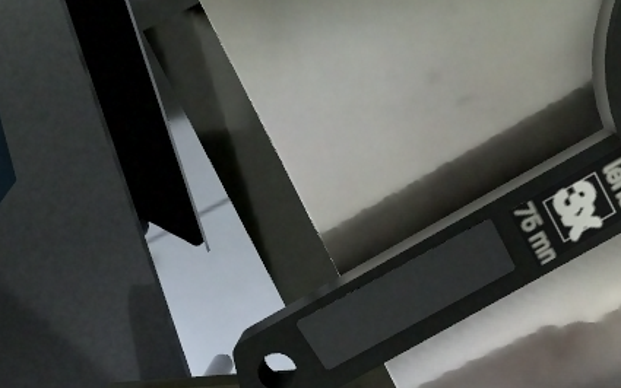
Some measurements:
(1) Checking: how far is the spot at [561, 293] from my camera right now?
Solution: The camera is 21.2 cm from the spot at [561, 293].
(2) Checking: how far is the spot at [241, 26] from my camera right now?
Solution: The camera is 20.9 cm from the spot at [241, 26].
(3) Checking: how far is the spot at [196, 91] from my camera right now?
Solution: The camera is 71.8 cm from the spot at [196, 91].
(4) Checking: how far is the spot at [363, 340] from my camera right now?
Solution: The camera is 20.6 cm from the spot at [363, 340].
(5) Checking: how far is the spot at [138, 223] from my camera right now?
Solution: The camera is 64.0 cm from the spot at [138, 223].
(6) Checking: how far is the spot at [53, 153] from my camera right now?
Solution: The camera is 63.2 cm from the spot at [53, 153].
(7) Tell me how far into the scene the spot at [586, 175] sits, measured from the camera.
Solution: About 19.5 cm from the camera.
